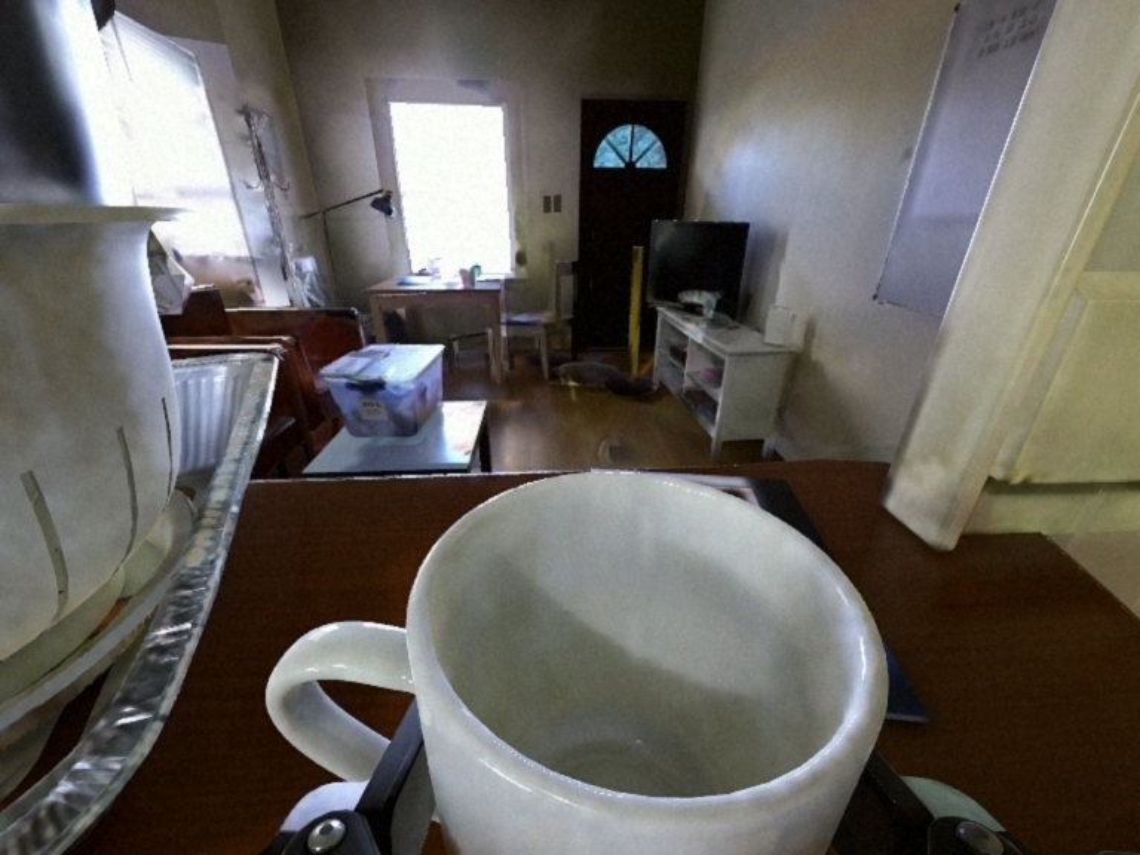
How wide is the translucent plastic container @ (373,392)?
approximately 47 centimetres
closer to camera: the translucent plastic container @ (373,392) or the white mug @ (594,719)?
the white mug
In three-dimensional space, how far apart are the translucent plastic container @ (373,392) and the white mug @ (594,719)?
approximately 168 centimetres
